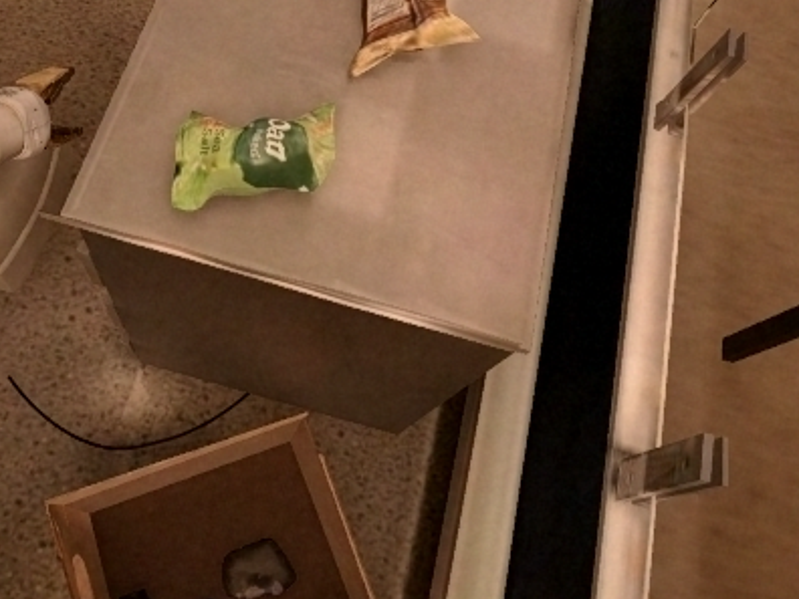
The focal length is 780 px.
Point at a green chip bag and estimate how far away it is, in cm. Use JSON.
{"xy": [212, 152], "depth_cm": 96.4}
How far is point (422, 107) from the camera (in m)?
1.108
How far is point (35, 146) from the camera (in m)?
1.027
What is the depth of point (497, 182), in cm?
107.7
